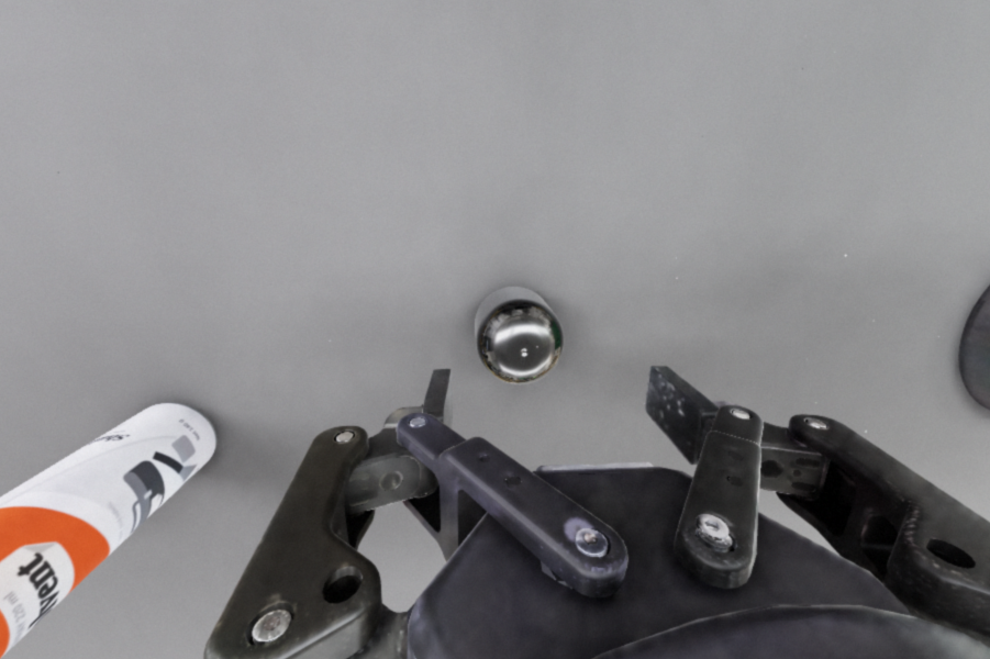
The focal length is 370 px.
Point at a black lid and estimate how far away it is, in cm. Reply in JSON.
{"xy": [525, 323], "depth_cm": 20.1}
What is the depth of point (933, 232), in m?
0.258
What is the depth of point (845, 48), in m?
0.224
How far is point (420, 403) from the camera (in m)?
0.263
